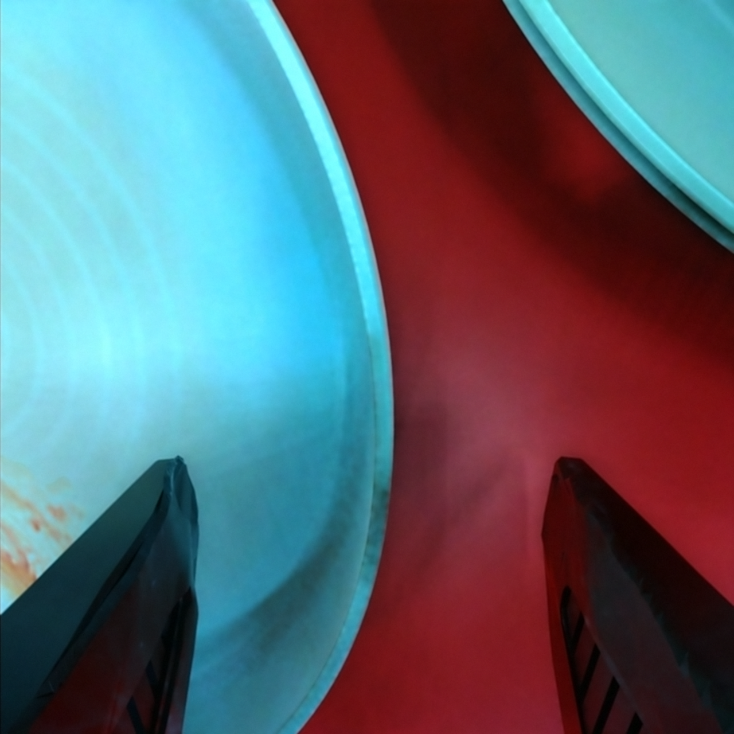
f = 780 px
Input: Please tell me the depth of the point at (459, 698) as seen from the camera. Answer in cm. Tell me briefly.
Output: Maybe 13.2 cm.
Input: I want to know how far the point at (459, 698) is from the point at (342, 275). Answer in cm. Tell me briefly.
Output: My estimate is 7.4 cm.
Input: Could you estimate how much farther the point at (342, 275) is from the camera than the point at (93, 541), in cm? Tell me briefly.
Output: 3.6 cm farther.
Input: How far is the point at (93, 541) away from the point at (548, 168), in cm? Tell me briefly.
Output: Roughly 7.0 cm.
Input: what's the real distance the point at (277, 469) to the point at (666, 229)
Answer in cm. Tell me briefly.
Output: Around 6.8 cm, point to point.
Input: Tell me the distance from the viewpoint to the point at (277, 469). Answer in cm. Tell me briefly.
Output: I'd estimate 12.6 cm.
